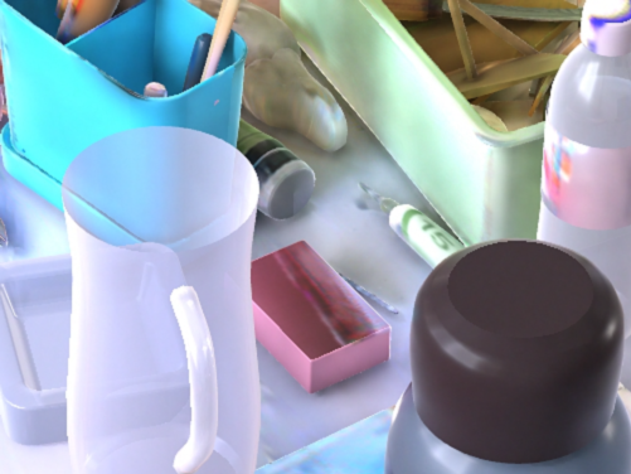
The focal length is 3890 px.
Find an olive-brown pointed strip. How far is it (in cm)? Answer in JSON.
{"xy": [523, 67], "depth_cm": 237.2}
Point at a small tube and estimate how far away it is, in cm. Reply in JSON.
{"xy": [433, 238], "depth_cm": 227.8}
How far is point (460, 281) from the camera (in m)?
1.916
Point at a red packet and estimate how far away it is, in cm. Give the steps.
Pixel: (321, 349)
Opposite edges: (274, 356), (347, 283)
Span in pixels = √((347 - 274)² + (356 - 283)²) = 103 px
True span ≈ 6.1 cm
Depth = focal length · true span / span in pixels = 3890 · 6.1 / 103 = 230.4 cm
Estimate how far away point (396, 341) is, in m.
2.234
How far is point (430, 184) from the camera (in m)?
2.311
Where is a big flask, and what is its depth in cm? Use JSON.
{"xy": [520, 333], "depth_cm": 188.9}
